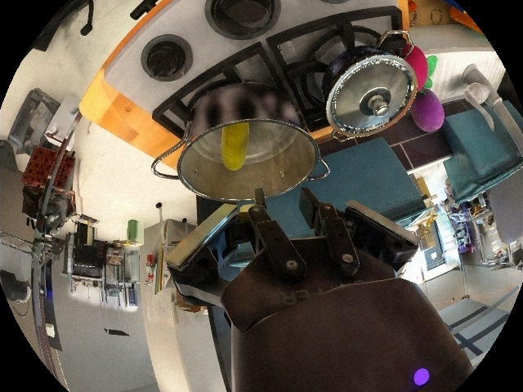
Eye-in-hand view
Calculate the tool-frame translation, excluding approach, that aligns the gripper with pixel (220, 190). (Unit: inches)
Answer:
left: 2.5 inches; down: 0.5 inches
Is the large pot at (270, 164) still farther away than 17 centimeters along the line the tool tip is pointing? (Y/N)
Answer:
N
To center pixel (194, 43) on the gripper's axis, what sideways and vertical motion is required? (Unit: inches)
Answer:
left: 2.9 inches; up: 5.5 inches
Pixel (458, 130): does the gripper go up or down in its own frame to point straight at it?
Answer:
up
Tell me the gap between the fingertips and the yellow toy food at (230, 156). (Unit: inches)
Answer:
2.7 inches
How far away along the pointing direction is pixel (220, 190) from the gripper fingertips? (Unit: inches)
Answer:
1.9 inches
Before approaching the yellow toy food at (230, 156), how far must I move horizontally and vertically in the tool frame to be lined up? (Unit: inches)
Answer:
left: 1.9 inches; up: 1.1 inches
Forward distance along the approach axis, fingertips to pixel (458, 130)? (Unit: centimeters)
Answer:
0.7 centimeters
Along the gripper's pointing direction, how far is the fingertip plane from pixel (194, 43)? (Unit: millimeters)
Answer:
12 millimeters
